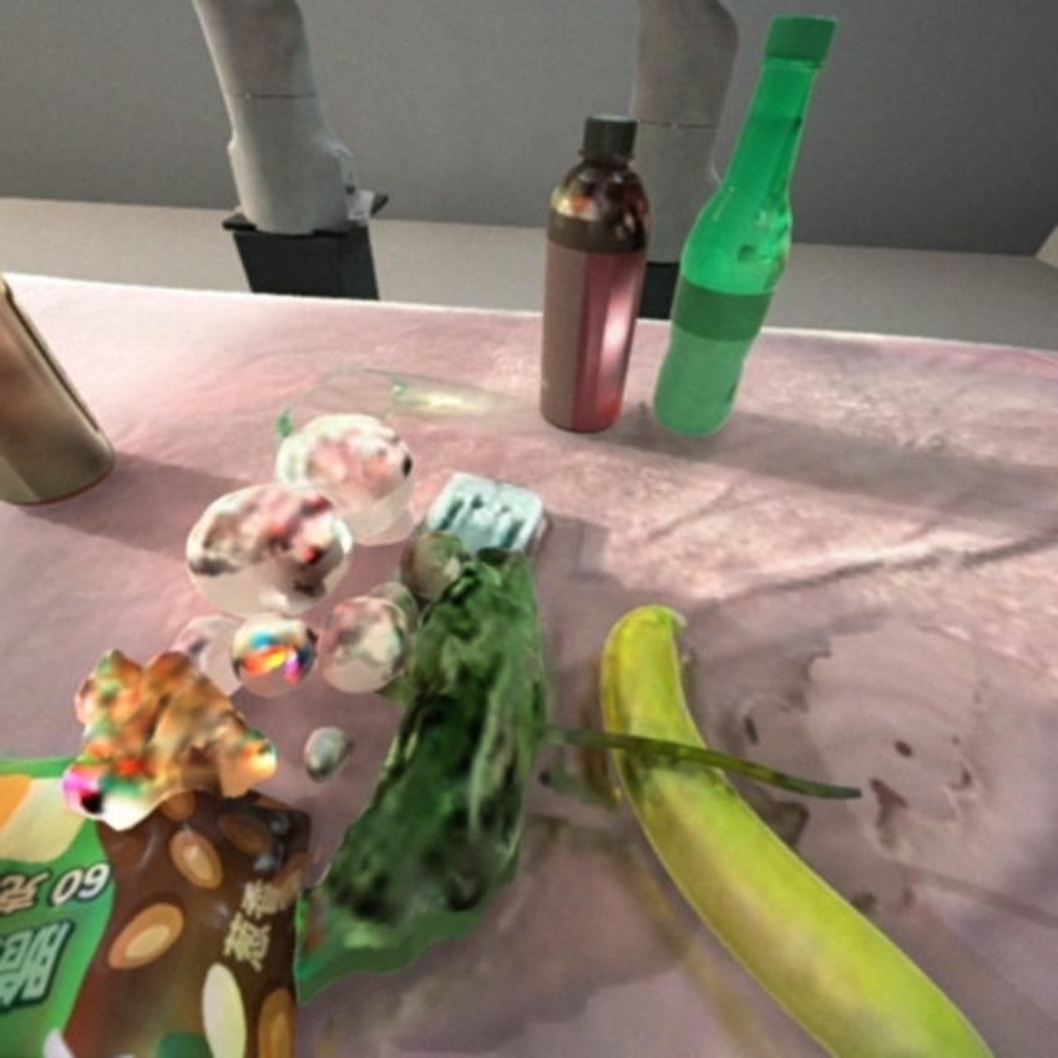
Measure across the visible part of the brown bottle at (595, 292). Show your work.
Real size ≈ 6.2 cm
Endpoints: (543, 286), (639, 298)
Apparent size = sqrt((639 - 543)^2 + (298 - 286)^2) = 97 px
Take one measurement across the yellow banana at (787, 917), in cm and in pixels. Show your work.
Real size ≈ 3.7 cm
Endpoints: (740, 964), (823, 883)
Apparent size = sqrt((823 - 740)^2 + (964 - 883)^2) = 116 px
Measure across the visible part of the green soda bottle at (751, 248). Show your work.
Real size ≈ 5.9 cm
Endpoints: (692, 228), (786, 260)
Apparent size = sqrt((786 - 692)^2 + (260 - 228)^2) = 99 px
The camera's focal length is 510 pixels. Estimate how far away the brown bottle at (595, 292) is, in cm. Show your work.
Depth = focal length * real size / apparent size = 510 * 6.2 / 97 = 32.6 cm
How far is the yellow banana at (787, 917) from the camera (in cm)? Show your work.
Depth = focal length * real size / apparent size = 510 * 3.7 / 116 = 16.3 cm
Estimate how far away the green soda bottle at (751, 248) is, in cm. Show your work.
Depth = focal length * real size / apparent size = 510 * 5.9 / 99 = 30.4 cm
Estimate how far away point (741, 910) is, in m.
0.160
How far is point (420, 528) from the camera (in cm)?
29.4
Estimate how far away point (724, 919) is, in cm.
16.3
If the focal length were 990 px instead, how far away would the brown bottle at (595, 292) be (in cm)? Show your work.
Depth = focal length * real size / apparent size = 990 * 6.2 / 97 = 63.3 cm
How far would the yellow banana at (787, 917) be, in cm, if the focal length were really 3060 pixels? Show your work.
Depth = focal length * real size / apparent size = 3060 * 3.7 / 116 = 97.6 cm
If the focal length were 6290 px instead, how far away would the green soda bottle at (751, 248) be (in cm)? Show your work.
Depth = focal length * real size / apparent size = 6290 * 5.9 / 99 = 374.9 cm
